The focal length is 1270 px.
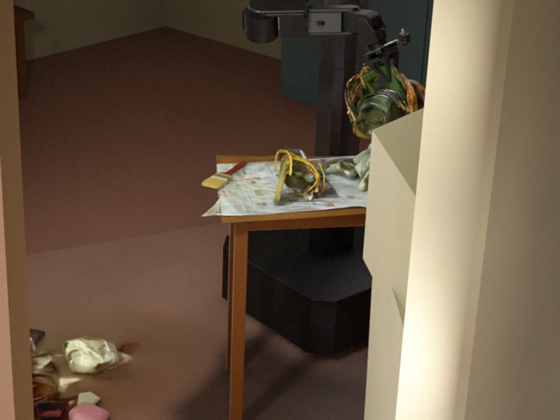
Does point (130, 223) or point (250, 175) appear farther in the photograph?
point (130, 223)

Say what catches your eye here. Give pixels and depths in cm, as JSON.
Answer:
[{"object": "red handled paintbrush", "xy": [214, 180], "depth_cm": 375.4}, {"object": "dark reddish-brown trapezoid", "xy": [46, 412], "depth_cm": 389.6}]

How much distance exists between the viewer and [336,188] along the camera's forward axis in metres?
3.762

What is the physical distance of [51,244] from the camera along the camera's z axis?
5.049 meters

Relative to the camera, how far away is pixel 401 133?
2.374 meters

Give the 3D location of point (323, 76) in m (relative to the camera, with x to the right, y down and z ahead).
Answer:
(0.146, -0.448, 4.256)

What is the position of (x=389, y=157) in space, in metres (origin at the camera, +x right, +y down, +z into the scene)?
(0.196, -0.094, 2.269)

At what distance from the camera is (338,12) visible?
365.6 cm

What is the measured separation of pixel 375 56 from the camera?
367.9 centimetres

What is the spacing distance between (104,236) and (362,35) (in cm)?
186.2

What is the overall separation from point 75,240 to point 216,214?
5.369 feet

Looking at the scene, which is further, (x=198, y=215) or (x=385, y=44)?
(x=198, y=215)

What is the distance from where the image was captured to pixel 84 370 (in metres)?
4.166

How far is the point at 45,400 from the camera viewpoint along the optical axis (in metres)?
3.967

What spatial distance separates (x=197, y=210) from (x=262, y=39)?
180.9 centimetres

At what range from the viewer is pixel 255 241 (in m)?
4.591

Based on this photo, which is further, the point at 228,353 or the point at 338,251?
the point at 338,251

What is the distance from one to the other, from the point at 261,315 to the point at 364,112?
1.114 metres
